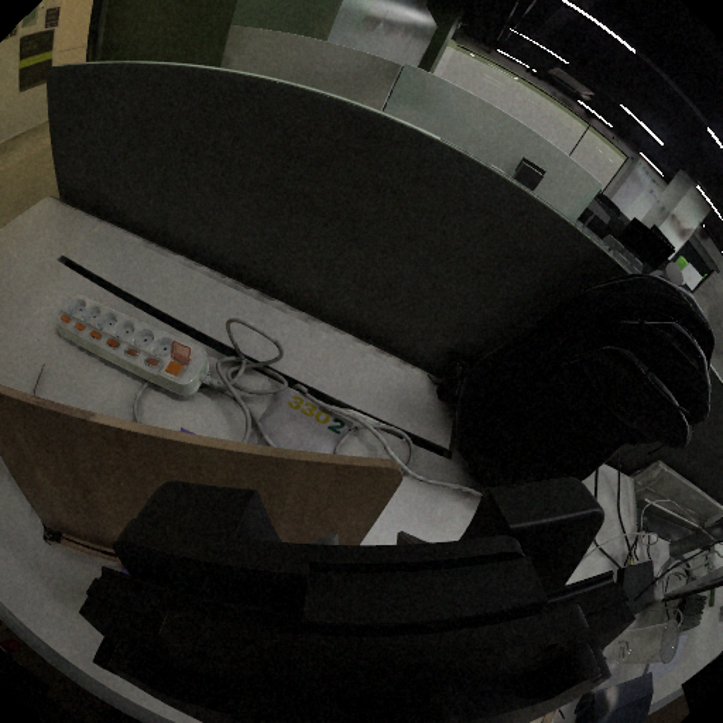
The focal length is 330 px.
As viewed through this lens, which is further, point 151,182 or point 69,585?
point 151,182

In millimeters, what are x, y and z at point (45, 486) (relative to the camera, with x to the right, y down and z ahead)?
(-319, 126, 209)

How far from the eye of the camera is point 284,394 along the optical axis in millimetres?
528

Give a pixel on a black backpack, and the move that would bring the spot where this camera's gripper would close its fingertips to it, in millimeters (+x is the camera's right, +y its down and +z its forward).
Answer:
[578,373], offset (304, -69, 256)

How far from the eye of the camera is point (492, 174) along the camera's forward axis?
37.1 centimetres

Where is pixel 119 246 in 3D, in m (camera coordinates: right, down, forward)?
(-0.545, -0.259, 0.577)

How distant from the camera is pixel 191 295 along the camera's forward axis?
576 millimetres

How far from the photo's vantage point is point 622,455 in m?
0.70

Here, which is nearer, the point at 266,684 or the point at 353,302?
the point at 266,684

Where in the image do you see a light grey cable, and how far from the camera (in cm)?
(247,434), 42.9 cm

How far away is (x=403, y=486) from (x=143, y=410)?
428 millimetres

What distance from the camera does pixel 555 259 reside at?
425mm

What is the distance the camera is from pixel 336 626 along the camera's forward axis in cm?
2.8

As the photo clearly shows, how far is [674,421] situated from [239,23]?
1.81 meters

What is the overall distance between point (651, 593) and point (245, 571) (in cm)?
109.0

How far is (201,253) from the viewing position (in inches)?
24.77

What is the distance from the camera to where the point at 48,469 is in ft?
0.65

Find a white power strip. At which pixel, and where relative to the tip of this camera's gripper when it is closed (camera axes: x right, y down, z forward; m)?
(150,362), offset (-0.316, -0.085, 0.279)

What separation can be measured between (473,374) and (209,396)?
438mm

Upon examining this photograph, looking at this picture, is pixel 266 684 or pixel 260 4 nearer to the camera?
pixel 266 684
